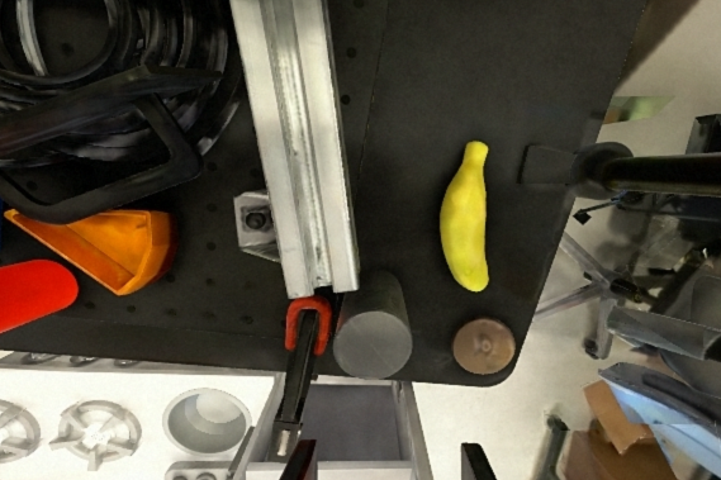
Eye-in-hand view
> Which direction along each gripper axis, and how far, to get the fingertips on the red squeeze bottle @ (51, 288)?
The hand-frame displacement from the fingertips to the red squeeze bottle @ (51, 288) is 0.202 m left, 0.057 m up and 0.058 m forward.
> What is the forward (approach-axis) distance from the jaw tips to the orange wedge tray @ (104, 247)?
Approximately 0.061 m.
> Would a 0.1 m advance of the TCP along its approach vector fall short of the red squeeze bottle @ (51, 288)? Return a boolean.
False
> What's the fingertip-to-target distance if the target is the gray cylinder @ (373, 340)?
0.055 m.
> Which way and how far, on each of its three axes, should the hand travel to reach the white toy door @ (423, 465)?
0.021 m right, 0.053 m down and 0.071 m forward in the gripper frame.
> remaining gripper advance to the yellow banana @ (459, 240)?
Approx. 0.069 m.
